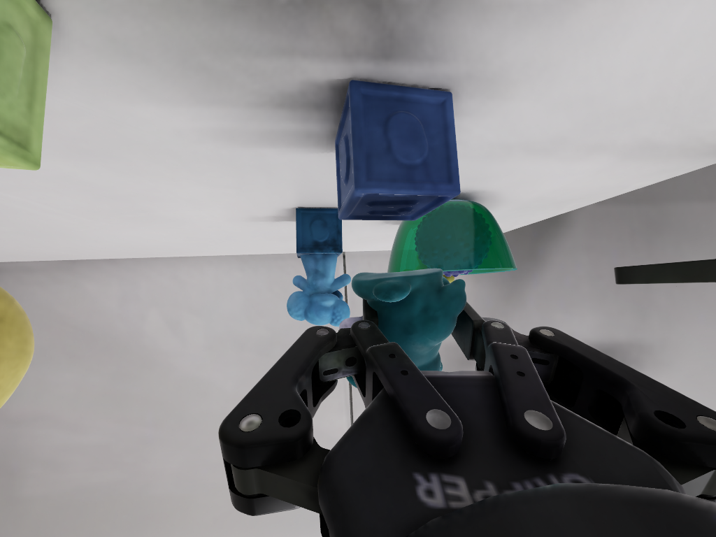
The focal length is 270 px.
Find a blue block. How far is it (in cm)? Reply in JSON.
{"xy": [381, 142], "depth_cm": 12.7}
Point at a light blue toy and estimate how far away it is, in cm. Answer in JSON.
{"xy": [325, 308], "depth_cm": 32.0}
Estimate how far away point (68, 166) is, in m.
0.197
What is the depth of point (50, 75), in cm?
11.7
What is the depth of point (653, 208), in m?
0.832
